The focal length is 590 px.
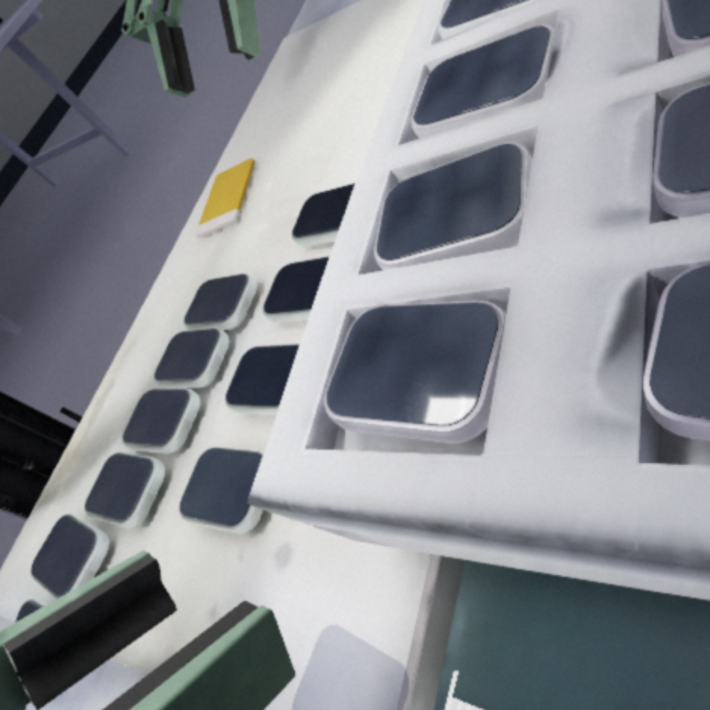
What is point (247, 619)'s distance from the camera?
0.15 m

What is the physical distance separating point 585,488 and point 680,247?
2.20 inches

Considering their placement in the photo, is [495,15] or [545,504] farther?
[495,15]

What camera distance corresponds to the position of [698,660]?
0.461ft

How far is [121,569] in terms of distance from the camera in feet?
0.67

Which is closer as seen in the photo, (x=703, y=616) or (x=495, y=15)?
(x=703, y=616)

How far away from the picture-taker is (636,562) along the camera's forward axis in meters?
0.10

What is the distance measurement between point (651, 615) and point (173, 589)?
20.0 centimetres

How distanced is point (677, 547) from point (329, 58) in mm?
476

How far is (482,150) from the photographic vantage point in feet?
0.60

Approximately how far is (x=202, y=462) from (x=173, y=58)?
1.139 feet

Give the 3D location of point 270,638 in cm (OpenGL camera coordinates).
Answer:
(-2.2, -7.5, -15.4)

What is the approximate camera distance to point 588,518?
10.7cm

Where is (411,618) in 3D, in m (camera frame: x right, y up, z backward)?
(0.019, -0.090, -0.199)

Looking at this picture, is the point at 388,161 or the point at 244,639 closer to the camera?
the point at 244,639

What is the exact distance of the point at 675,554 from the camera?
97 mm

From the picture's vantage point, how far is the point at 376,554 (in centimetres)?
21.9
